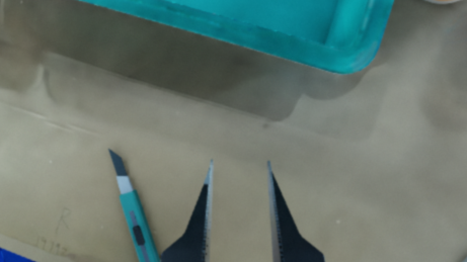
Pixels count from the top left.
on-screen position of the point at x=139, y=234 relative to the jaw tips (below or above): below
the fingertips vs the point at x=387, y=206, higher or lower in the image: higher
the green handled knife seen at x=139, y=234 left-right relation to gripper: left
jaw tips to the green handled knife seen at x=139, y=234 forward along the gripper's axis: 2 in
